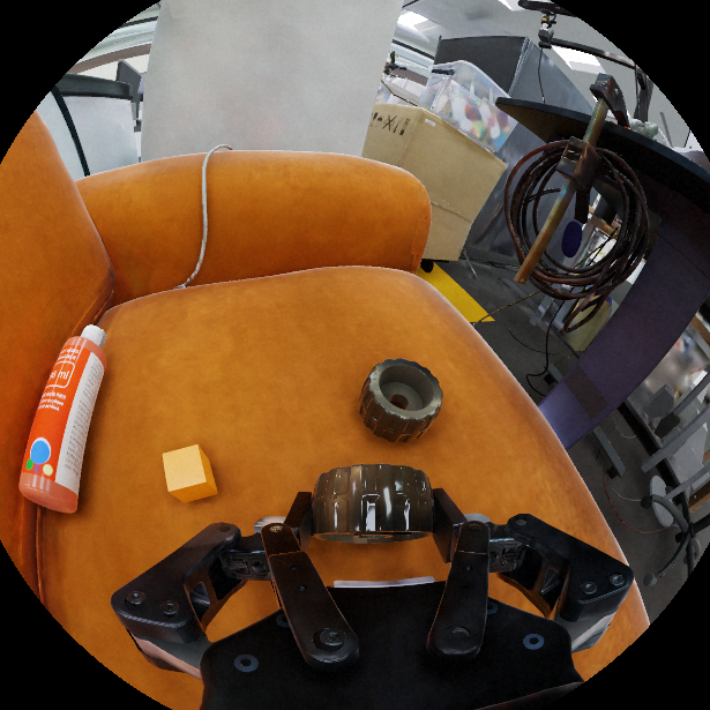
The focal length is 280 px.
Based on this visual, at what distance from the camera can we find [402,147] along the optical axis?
33.48 inches

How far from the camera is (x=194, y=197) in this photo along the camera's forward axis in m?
0.269

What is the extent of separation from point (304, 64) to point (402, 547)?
2.261 ft

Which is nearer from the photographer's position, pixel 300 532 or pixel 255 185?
pixel 300 532

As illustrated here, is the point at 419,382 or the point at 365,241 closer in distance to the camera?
the point at 419,382

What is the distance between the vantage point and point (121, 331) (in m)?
0.227

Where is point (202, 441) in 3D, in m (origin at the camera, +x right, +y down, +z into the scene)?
(-0.107, 0.061, 0.169)

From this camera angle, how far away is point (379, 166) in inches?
15.42

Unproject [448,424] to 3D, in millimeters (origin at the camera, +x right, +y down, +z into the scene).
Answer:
(78, 58, 217)

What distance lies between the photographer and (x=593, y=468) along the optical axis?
0.730 m

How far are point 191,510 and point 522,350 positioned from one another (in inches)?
54.88

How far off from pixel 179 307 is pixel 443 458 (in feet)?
1.001

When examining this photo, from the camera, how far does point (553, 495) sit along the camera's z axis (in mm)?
176

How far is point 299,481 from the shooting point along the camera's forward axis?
16.5cm

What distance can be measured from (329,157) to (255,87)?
22.3 centimetres

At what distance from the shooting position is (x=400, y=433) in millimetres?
183

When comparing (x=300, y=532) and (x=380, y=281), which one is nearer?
(x=300, y=532)
